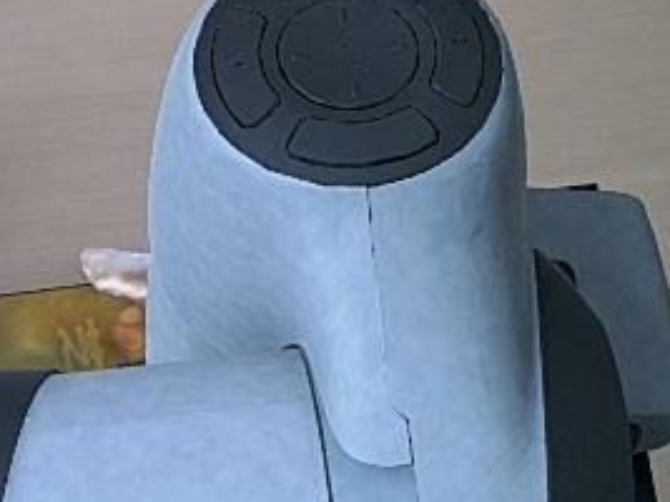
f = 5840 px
Query: farther from camera: the spot at x=432, y=64 or the spot at x=613, y=79?
a. the spot at x=613, y=79
b. the spot at x=432, y=64
Result: a. the spot at x=613, y=79
Query: farther from camera: the spot at x=467, y=485 or the spot at x=144, y=282?
a. the spot at x=467, y=485
b. the spot at x=144, y=282
Result: b. the spot at x=144, y=282
Query: Quick one: depth of the spot at x=623, y=254?
a. 2.48 m
b. 0.85 m
c. 4.25 m
d. 1.45 m
Result: d. 1.45 m
